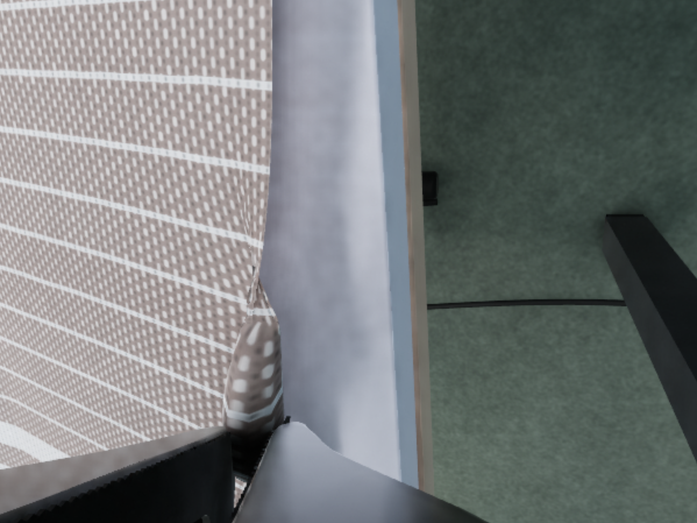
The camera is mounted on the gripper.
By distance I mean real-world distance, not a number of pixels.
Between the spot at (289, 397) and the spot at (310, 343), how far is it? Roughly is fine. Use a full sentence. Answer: Measured in 3D, the distance from the spot at (310, 343) to the spot at (289, 397) is 0.02 m.
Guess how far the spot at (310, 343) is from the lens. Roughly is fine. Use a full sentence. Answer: Seen from the camera, the spot at (310, 343) lies at a depth of 0.12 m.
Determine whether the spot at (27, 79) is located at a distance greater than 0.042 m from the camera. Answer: Yes
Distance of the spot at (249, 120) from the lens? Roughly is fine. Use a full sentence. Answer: In this image, the depth of the spot at (249, 120) is roughly 0.08 m.
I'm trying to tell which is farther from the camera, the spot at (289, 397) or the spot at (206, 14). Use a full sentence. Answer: Of the spot at (289, 397) and the spot at (206, 14), the camera is farther from the spot at (289, 397).
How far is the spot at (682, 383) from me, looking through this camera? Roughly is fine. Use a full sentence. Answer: The photo places the spot at (682, 383) at a depth of 0.39 m.
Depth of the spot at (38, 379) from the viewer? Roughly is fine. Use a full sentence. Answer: The spot at (38, 379) is at a depth of 0.14 m.
